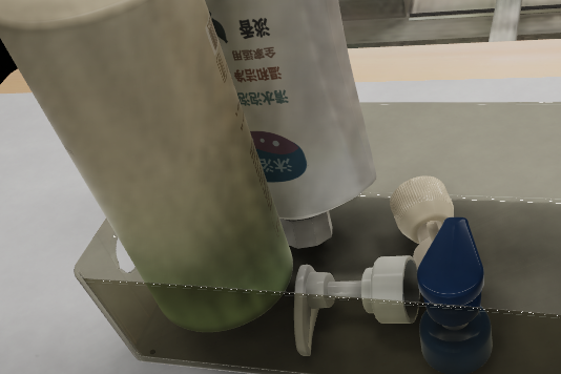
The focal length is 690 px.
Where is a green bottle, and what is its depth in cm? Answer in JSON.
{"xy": [144, 45], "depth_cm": 24.9}
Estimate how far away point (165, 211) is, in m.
0.298
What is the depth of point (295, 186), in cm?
38.3
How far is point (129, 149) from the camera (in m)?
0.274
